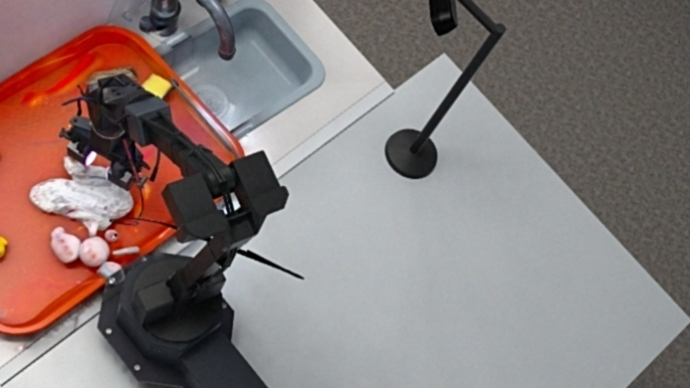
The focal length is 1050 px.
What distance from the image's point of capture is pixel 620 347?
58.22 inches

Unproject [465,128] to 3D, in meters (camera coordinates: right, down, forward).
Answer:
(0.180, -0.097, 1.569)

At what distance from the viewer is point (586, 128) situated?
258.6cm

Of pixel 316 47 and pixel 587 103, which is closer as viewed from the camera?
pixel 316 47

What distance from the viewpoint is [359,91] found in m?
1.540

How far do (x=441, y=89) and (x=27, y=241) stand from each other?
0.653 m

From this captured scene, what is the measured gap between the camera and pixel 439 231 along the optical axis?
148.0 centimetres

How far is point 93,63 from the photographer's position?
1430 mm

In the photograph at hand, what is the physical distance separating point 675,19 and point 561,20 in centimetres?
34.9

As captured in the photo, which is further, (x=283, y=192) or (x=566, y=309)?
(x=566, y=309)

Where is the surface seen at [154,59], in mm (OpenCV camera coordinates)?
(-262, -186, 1444)

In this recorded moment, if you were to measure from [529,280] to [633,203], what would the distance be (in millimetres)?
1131

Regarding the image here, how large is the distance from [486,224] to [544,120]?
1113 mm

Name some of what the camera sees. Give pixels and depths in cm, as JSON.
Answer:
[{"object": "pink plush animal", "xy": [97, 252], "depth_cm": 128.0}]

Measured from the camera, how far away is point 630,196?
8.310ft

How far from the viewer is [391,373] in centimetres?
136.6

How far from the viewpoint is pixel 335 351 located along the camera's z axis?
4.453ft

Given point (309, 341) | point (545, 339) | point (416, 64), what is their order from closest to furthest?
point (309, 341) < point (545, 339) < point (416, 64)
